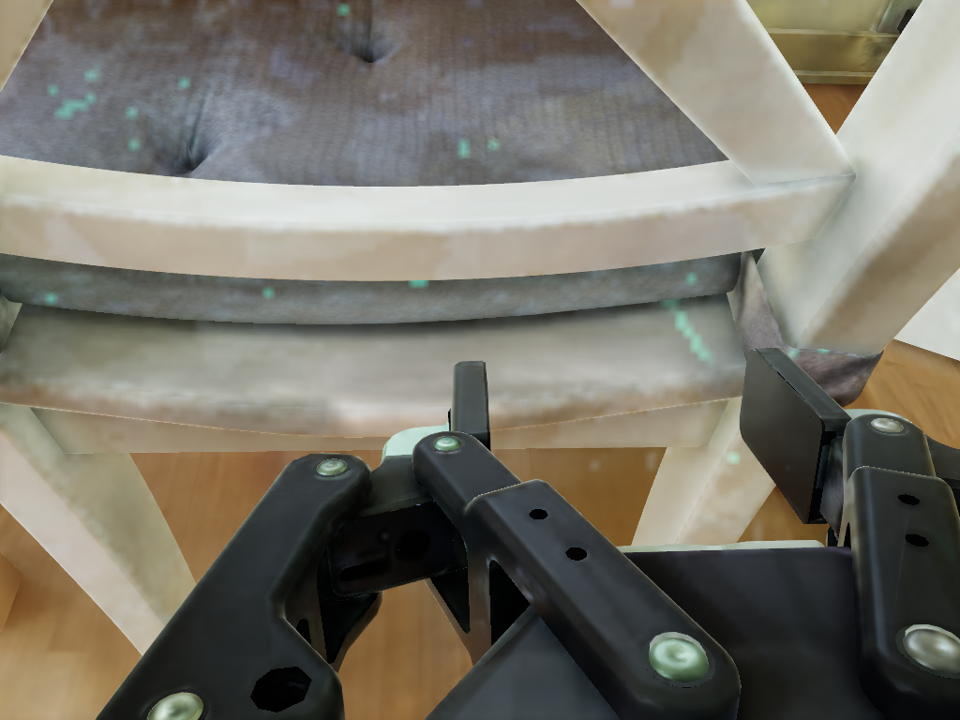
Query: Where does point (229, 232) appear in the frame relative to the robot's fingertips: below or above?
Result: In the frame, point (229, 232) is above the robot's fingertips.
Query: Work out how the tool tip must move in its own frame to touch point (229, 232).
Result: In gripper coordinates, the offset from the fingertips to point (229, 232) is 10.0 centimetres left, 2.6 centimetres up and 5.0 centimetres forward.
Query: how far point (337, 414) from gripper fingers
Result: 12.6 centimetres.
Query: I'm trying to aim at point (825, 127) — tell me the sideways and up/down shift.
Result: Needs 6.4 centimetres right and 5.3 centimetres up to point at point (825, 127).
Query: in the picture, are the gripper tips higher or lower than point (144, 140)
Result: The gripper tips are lower in the picture.
